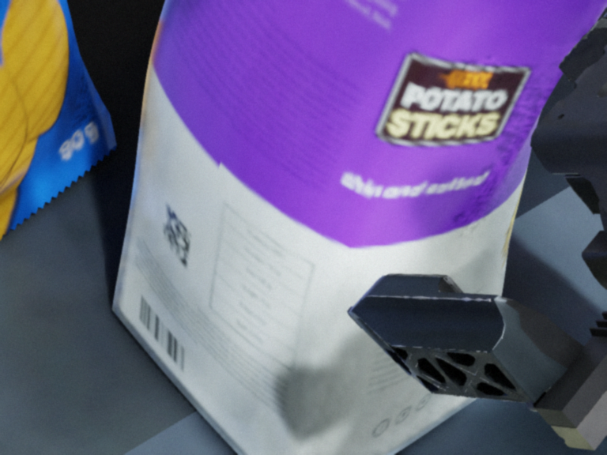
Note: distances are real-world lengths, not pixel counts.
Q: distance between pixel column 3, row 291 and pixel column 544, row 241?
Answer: 7.9 inches
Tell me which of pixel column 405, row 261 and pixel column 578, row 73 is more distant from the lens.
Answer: pixel column 405, row 261
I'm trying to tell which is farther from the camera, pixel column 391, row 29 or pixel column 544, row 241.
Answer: pixel column 544, row 241
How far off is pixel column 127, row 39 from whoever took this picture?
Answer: 38.8 inches
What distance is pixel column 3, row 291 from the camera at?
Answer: 34.3 inches
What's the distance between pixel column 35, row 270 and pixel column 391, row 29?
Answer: 8.8 inches
